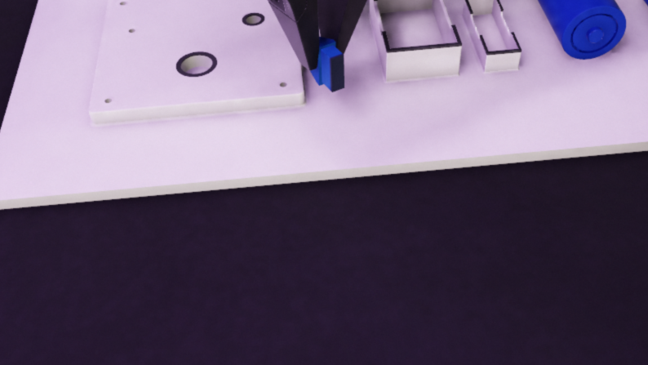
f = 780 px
Operator: Distance from camera to the thick blue cylinder near (584, 24) minus distance to pixel (308, 33): what is it?
[A] 0.030 m [B] 0.063 m [C] 0.130 m [D] 0.269 m
Robot: [B]
Operator: Distance from camera to pixel (19, 12) minus distance to the small blue block near (325, 73): what is it?
[A] 0.125 m [B] 0.192 m
Robot: [A]
Operator: Could you estimate how far pixel (575, 95) is from the camera?
[A] 0.218 m [B] 0.402 m [C] 0.741 m [D] 0.118 m
Robot: [B]
Operator: Is pixel (601, 68) in excess of 0.9 m from the lens?
[A] Yes [B] No
Robot: [B]
Operator: Let me know the depth of pixel (333, 179).
[A] 0.740 m [B] 0.375 m [C] 1.461 m
Robot: [B]
Operator: What's the camera's distance to pixel (583, 7)?
[A] 0.187 m [B] 0.401 m
Robot: [B]
Operator: In this picture, how far from the camera is pixel (597, 112)?
[A] 0.157 m [B] 0.248 m [C] 0.392 m [D] 0.620 m
Robot: [C]
